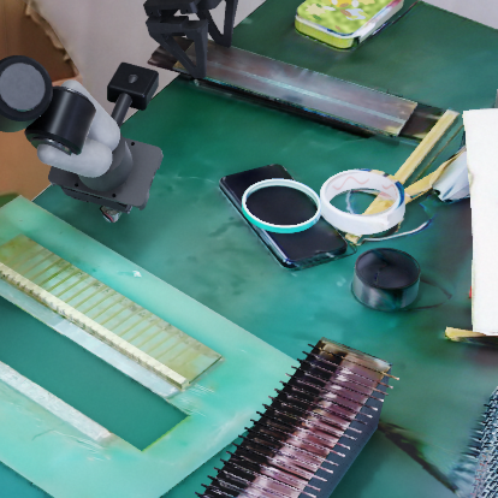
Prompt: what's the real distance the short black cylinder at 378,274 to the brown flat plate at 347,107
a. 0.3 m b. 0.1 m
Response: a. 0.3 m

